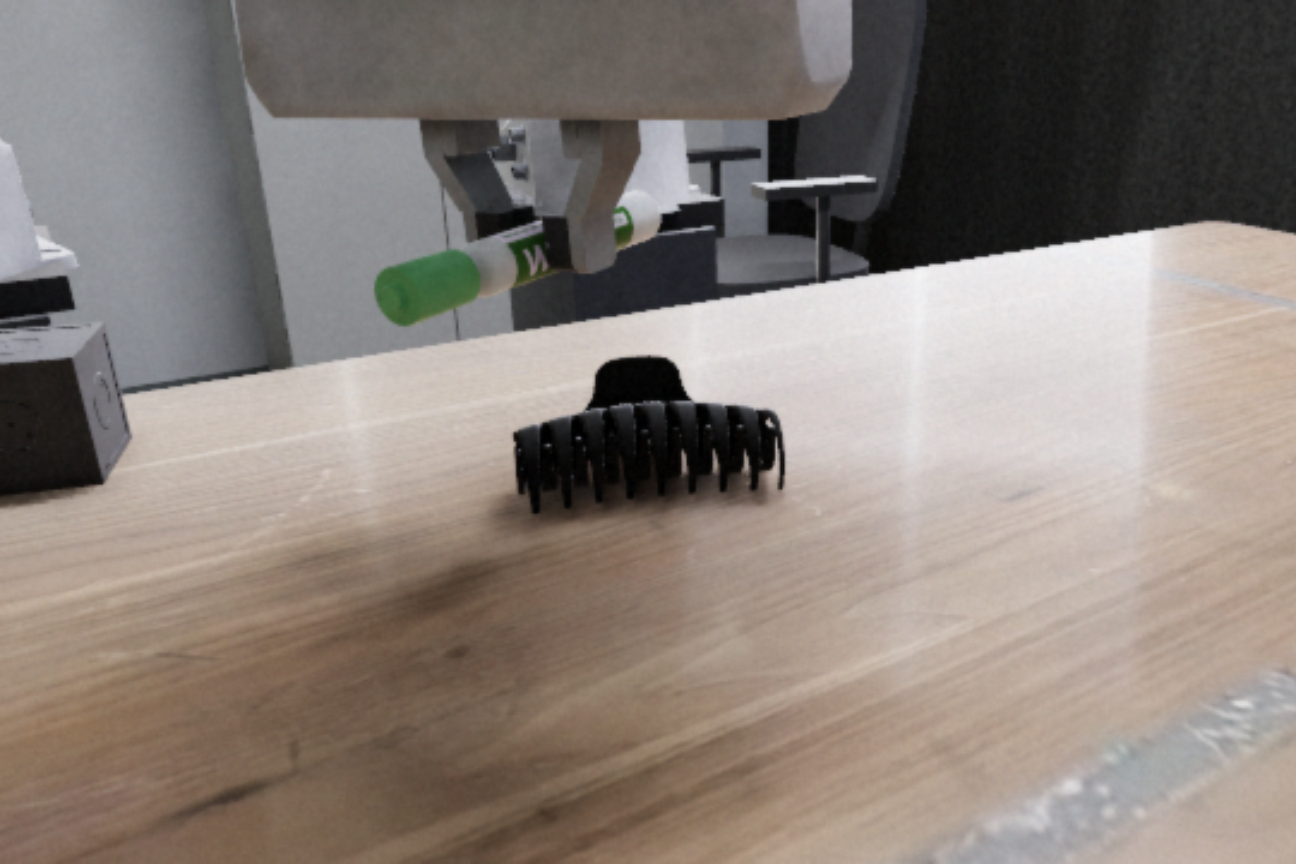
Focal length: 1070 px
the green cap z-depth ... 28.3 centimetres
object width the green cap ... 1.6 centimetres
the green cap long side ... 3.0 centimetres
